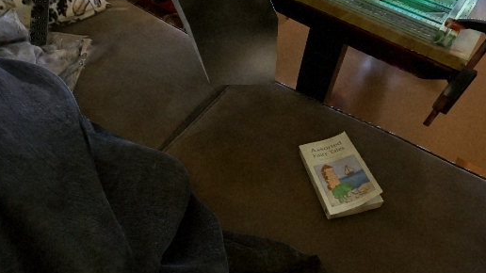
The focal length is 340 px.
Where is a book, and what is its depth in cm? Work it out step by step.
Pixel: (341, 178)
Opposite edges: (326, 139), (358, 212)
Size in pixels = sqrt((358 - 326)**2 + (212 - 139)**2) = 80 px
Actual size ~ 19.5 cm
Distance from the camera = focal length * actual size / size in pixels = 340 * 19.5 / 80 = 82.9 cm
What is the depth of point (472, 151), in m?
1.476
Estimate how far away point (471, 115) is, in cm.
162.4
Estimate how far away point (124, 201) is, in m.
0.530
